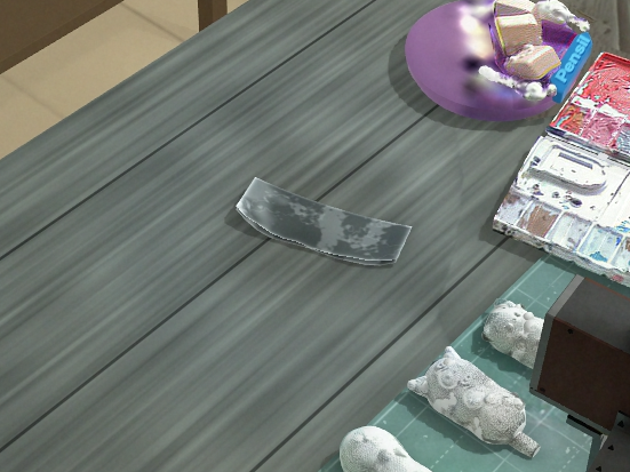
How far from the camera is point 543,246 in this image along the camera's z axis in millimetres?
1141

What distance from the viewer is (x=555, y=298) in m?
1.110

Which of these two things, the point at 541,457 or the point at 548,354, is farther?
the point at 541,457

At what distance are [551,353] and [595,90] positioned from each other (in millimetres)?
516

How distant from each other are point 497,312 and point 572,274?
0.327 ft

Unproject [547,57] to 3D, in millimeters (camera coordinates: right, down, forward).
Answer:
(227, -175, 1274)

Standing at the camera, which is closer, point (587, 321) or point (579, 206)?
point (587, 321)

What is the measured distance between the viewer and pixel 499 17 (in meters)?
1.319

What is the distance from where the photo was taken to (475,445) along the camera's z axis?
1.005m

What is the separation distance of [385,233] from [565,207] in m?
0.166

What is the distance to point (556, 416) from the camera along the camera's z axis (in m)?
1.026

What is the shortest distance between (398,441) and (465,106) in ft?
1.305

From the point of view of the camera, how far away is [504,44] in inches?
50.80

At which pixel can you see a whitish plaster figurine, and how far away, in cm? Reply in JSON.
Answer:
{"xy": [478, 399], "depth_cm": 99.8}

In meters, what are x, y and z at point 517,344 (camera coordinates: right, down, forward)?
(0.163, 0.087, 1.049)

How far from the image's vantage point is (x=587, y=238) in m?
1.147

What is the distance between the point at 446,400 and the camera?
1009 mm

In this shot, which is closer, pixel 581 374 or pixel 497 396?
pixel 581 374

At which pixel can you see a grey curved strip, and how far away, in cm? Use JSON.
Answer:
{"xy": [264, 198], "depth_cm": 117.4}
